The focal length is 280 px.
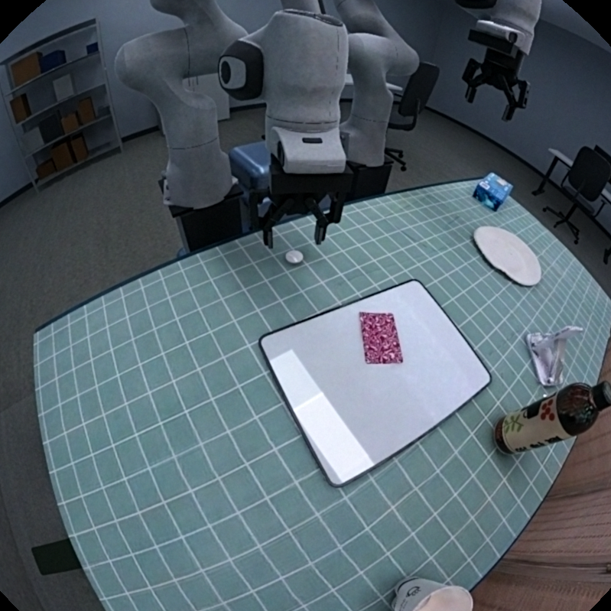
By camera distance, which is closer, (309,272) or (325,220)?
(325,220)

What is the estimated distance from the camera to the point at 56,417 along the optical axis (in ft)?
0.896

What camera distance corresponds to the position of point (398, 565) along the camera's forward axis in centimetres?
21.3

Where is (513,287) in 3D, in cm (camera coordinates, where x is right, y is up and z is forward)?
(45.3, 4.3, 49.8)

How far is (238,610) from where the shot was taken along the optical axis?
6.69 inches

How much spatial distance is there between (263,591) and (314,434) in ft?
0.671

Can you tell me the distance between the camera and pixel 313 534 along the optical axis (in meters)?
0.238

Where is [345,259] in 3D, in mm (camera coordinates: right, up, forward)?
(70, 81, 492)

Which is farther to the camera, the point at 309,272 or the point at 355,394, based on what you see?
the point at 309,272

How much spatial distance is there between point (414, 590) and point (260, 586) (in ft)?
0.540

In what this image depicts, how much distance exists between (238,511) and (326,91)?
0.461 meters

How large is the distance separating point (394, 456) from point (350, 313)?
0.699ft

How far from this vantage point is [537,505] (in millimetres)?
239

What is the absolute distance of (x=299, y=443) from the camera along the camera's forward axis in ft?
0.995

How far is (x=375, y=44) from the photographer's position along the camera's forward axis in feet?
1.477

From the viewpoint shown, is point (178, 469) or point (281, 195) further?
point (281, 195)

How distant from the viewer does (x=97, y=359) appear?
33.8cm
